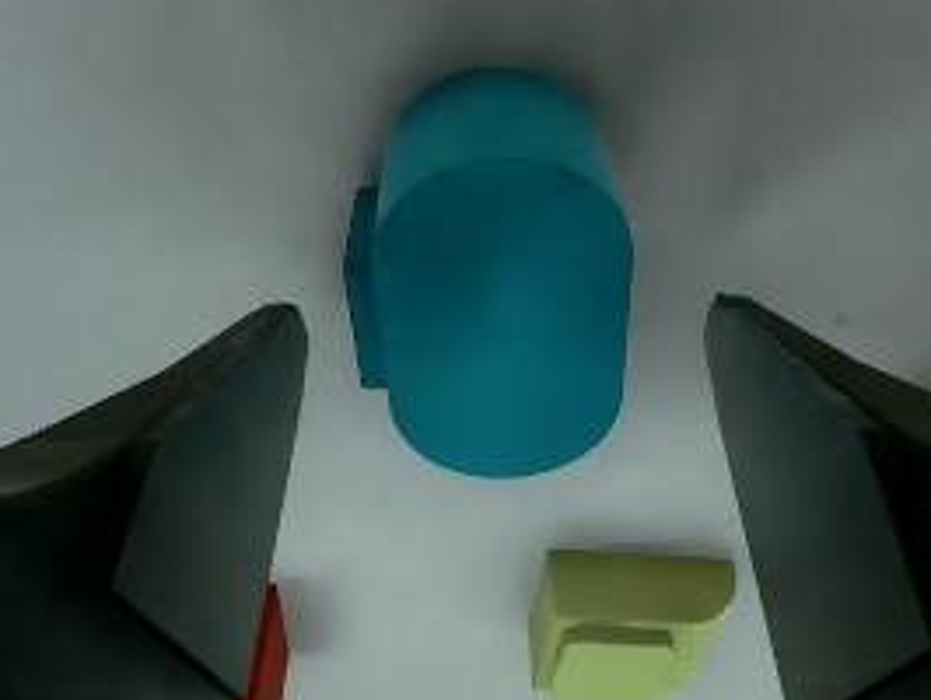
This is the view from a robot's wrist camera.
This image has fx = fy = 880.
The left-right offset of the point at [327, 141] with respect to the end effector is 3.0 cm left.
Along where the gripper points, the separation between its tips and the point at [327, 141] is 2.3 cm.
